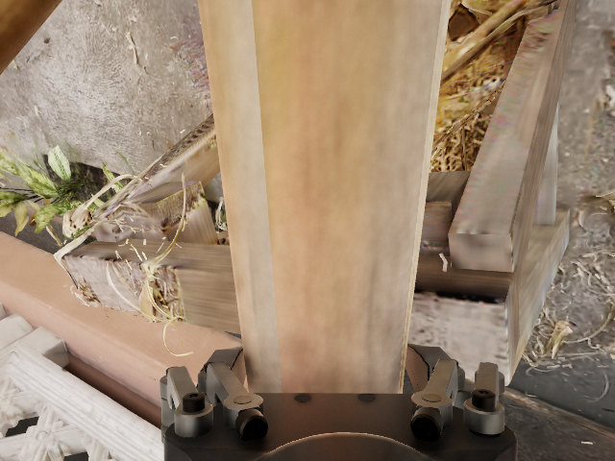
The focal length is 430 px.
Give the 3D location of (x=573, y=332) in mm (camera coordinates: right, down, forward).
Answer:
(398, 153, 649)

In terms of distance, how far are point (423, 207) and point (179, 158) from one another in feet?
1.236

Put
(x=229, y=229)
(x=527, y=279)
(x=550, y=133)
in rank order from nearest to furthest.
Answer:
1. (x=229, y=229)
2. (x=527, y=279)
3. (x=550, y=133)

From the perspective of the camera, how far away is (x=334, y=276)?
0.470 feet

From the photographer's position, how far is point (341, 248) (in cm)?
13.9

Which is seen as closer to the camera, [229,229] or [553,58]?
[229,229]

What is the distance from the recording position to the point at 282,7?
10.7 centimetres

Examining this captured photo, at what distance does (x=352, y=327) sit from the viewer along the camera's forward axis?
0.506 ft

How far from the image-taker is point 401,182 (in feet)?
0.445

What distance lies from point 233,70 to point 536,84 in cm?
28.3

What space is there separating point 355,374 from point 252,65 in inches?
4.53

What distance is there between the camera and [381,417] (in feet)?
0.402

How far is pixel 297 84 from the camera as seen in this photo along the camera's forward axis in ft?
0.379

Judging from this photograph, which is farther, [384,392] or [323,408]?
[384,392]

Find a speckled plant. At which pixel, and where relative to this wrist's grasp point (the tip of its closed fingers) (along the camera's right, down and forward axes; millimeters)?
(33, 176), offset (-689, -196, 841)

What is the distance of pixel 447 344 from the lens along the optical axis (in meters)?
0.229

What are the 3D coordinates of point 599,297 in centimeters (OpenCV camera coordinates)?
(41.9, 9.6, 62.1)

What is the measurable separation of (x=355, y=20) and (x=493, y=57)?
0.385 meters
